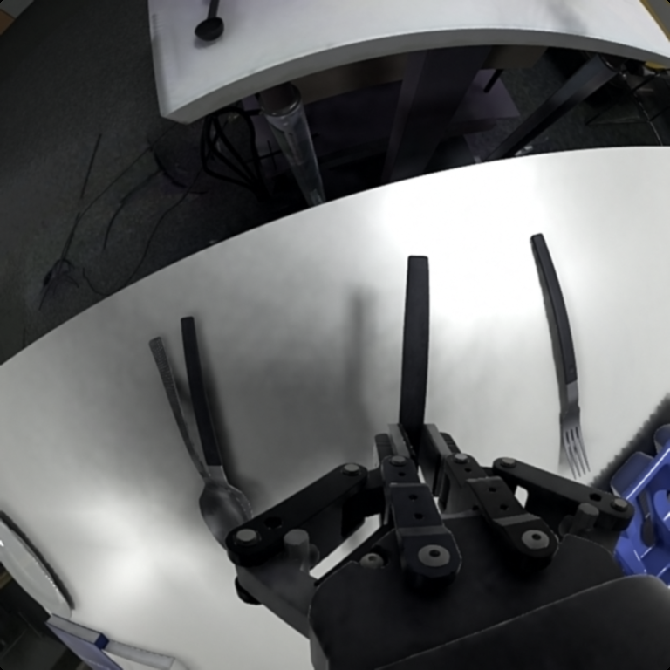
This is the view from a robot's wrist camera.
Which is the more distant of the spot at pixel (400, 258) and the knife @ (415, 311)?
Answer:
The spot at pixel (400, 258)
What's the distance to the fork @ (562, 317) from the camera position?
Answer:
19.0 cm
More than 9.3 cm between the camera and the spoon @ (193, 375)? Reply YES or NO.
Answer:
YES
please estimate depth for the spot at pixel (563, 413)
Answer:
20.7 cm
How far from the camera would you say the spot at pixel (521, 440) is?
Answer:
21.2 cm
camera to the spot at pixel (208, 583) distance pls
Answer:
25.0 cm
